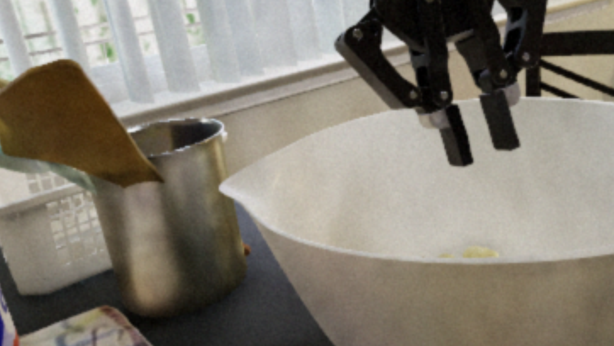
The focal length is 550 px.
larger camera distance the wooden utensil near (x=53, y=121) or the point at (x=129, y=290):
point at (x=129, y=290)
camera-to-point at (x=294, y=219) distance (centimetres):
40.8
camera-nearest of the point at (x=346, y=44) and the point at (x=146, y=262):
point at (x=346, y=44)
